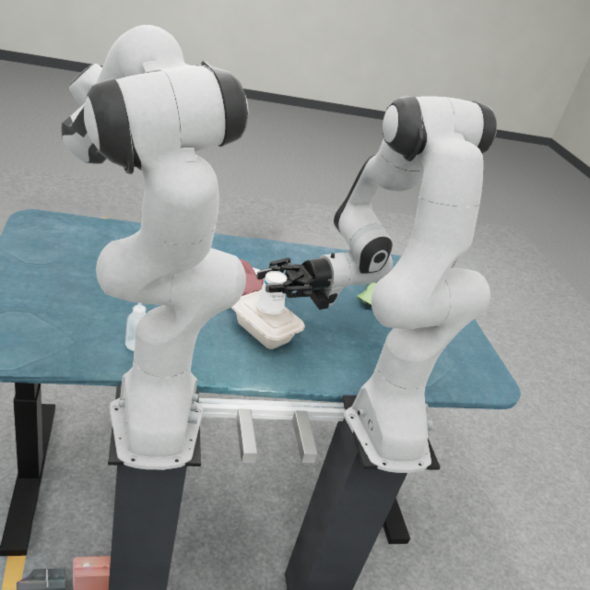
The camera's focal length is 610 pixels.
Prompt: What's the distance from my viewpoint to the beige container located at (253,332), in meters? Number only.
Response: 1.51

Prompt: For the point at (87,560) and the point at (571,564), which is farther from the camera?
Response: point at (571,564)

Prompt: I want to know how far the beige container located at (253,332) is from the point at (402,306). (Unit: meters) Number only.
Response: 0.50

Prompt: What's the distance to the white paper cup located at (272,305) from the camera position, in meters? Number only.
Response: 1.47

